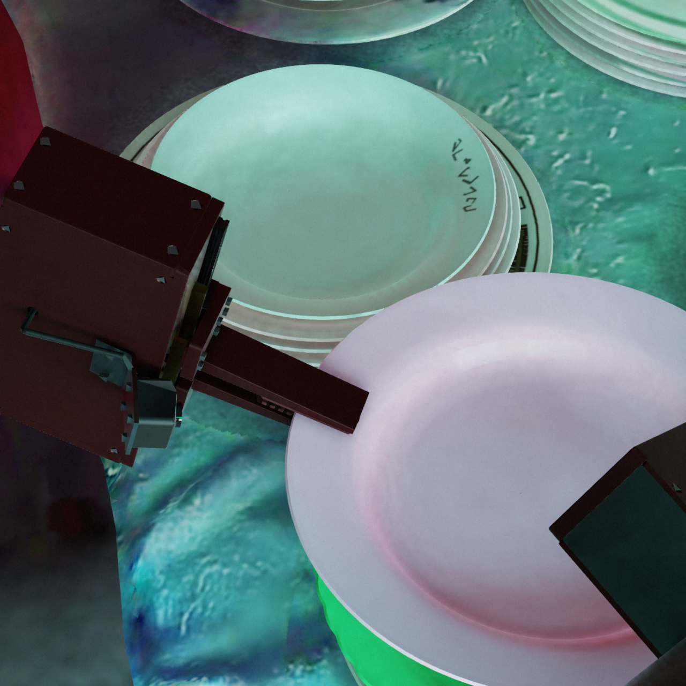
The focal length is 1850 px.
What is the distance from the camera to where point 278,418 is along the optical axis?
82.9 cm

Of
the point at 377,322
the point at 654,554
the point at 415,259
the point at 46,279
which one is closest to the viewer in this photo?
the point at 654,554

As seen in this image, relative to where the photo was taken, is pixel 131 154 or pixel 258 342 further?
pixel 131 154

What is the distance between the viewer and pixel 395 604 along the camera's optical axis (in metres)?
0.762

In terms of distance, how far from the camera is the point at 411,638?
0.749 metres

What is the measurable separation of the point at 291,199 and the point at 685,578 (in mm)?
469

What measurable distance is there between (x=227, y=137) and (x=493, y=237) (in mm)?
162

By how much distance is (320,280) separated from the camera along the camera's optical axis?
0.987 meters

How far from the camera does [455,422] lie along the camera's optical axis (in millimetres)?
852

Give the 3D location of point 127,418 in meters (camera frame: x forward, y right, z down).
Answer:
(0.793, -0.093, 0.032)

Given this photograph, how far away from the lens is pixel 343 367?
0.843 m

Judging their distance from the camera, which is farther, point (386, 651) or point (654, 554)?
point (386, 651)

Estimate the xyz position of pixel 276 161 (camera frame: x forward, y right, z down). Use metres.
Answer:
(1.037, -0.037, -0.102)

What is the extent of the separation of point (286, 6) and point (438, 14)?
0.314 ft

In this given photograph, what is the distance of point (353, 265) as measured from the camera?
994mm

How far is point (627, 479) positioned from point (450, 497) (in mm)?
221

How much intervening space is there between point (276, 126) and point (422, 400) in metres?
0.246

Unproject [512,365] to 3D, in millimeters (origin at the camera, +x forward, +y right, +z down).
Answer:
(870, 80, 11)

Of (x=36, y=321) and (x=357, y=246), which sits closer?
(x=36, y=321)

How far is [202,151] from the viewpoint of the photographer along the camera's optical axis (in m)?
1.011

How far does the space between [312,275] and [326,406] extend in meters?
0.181

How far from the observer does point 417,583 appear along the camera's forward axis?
78.7 centimetres

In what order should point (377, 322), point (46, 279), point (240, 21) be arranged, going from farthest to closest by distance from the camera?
point (240, 21)
point (377, 322)
point (46, 279)
